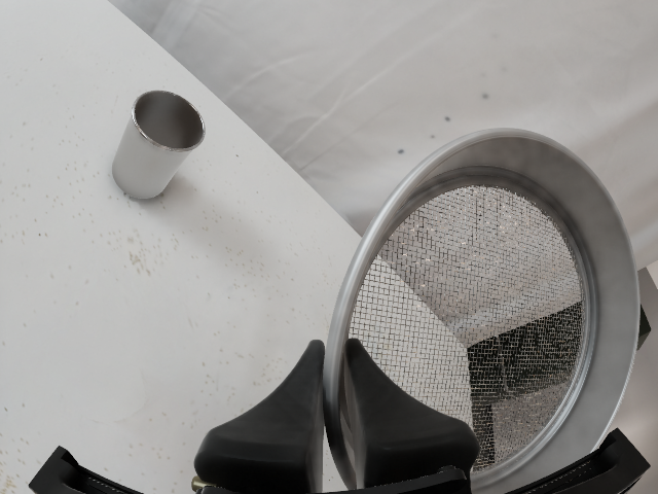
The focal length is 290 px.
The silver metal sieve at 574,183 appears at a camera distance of 4.9 in.
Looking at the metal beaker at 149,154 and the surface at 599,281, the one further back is the metal beaker at 149,154.
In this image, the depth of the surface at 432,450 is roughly 1.7 in.
